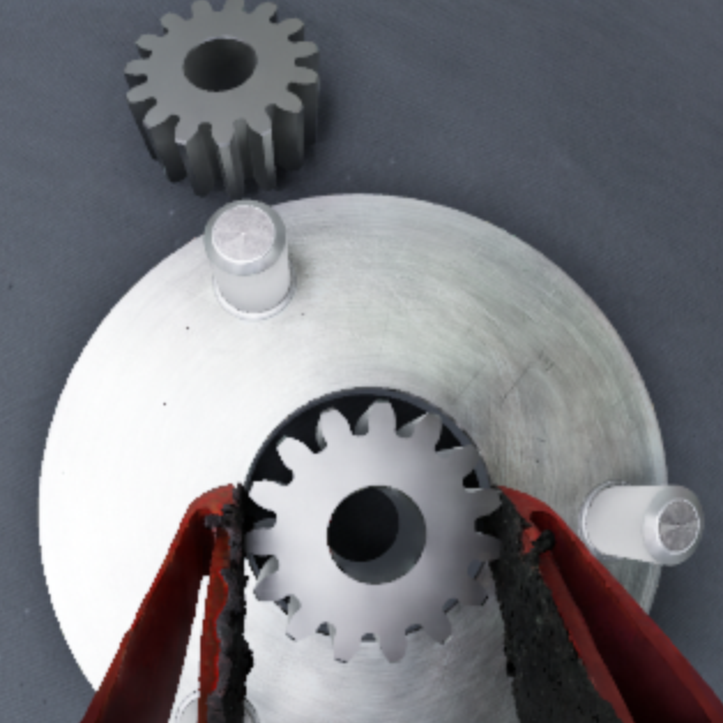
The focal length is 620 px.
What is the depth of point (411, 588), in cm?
9.0
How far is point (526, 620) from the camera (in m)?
0.074
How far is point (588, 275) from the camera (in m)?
0.135
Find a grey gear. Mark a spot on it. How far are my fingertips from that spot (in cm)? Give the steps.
Where the fingertips would meet: pixel (368, 519), depth ≈ 10.3 cm
Grey gear: pixel (401, 475), depth ≈ 9.3 cm
Forward = object depth - fingertip depth = 9.3 - 10.3 = -1.0 cm
Right of the fingertips ≈ 0.4 cm
Down from the fingertips ≈ -0.9 cm
Distance = sqrt(forward^2 + right^2 + down^2) = sqrt((-1.0)^2 + 0.4^2 + (-0.9)^2) = 1.4 cm
